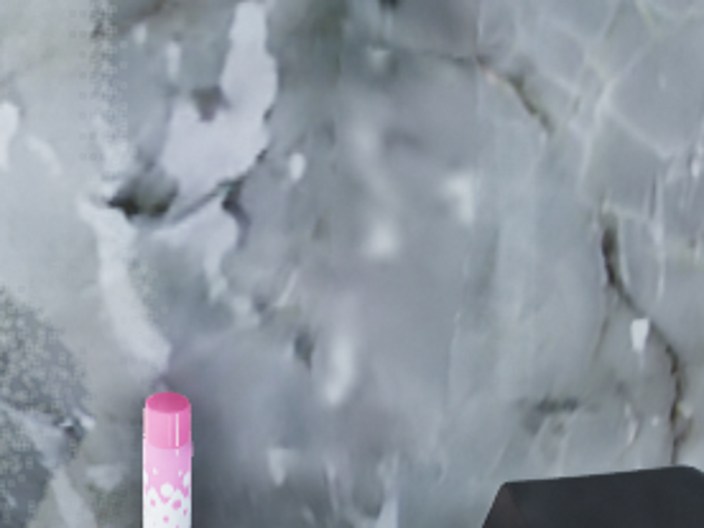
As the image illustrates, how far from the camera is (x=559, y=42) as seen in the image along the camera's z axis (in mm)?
122

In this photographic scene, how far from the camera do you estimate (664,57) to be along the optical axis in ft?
0.405

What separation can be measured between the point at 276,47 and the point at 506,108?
0.136ft

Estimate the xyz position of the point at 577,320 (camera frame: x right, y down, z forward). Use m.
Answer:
(0.045, 0.011, 0.141)

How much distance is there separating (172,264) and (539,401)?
7.9cm

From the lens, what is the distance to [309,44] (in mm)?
120

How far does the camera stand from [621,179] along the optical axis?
0.131 metres

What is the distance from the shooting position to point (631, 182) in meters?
0.132

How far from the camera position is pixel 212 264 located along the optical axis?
13.3cm

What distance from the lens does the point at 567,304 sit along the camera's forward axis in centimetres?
14.0

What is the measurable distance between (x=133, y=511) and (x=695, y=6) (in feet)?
0.510

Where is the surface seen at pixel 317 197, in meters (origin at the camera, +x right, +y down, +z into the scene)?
(-0.006, -0.012, 0.129)

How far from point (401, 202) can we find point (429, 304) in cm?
2.1

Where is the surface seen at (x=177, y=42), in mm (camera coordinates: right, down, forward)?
(-29, -38, 118)

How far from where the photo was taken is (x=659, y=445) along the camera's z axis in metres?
0.154

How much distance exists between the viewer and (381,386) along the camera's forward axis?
144 mm
